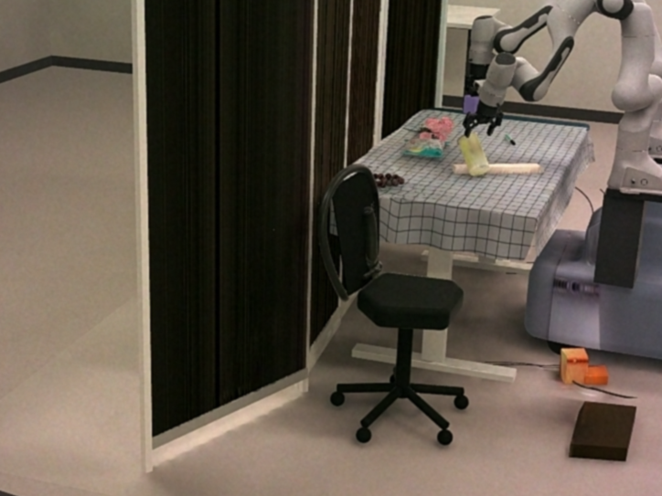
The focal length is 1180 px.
* **the pink flower bouquet @ x=442, y=135 z-depth:** 468 cm
* **closer to camera (the yellow green cylinder @ x=474, y=162 vs the office chair @ x=443, y=303):** the office chair
* **further back: the point at x=198, y=286 or the long white cardboard box @ x=523, y=170:** the long white cardboard box @ x=523, y=170
* **closer: the point at x=514, y=325 or the point at x=398, y=443:** the point at x=398, y=443
* **line length the point at x=312, y=235 to the dark brown box @ x=602, y=428:** 116 cm
* **true distance the long white cardboard box @ x=523, y=170 to the office chair @ x=443, y=303:** 87 cm
* **the orange block @ x=571, y=364 depth estimate:** 417 cm
